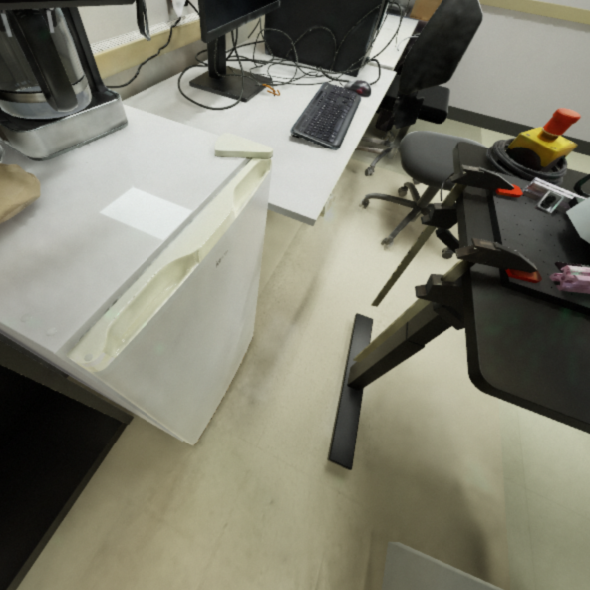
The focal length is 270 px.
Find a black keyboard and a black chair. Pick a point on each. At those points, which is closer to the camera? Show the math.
Black keyboard: pixel (323, 123), depth ~ 87.6 cm
Black chair: pixel (442, 51), depth ~ 129.6 cm
Comparison: 87.6 < 129.6
Closer to the camera: black keyboard
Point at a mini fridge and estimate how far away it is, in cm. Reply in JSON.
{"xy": [170, 328], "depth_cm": 39.1}
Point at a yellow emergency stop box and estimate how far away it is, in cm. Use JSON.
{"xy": [552, 146], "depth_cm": 51.4}
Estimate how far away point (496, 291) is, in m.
0.375
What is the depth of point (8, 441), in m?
0.868
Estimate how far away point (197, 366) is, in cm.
58.2
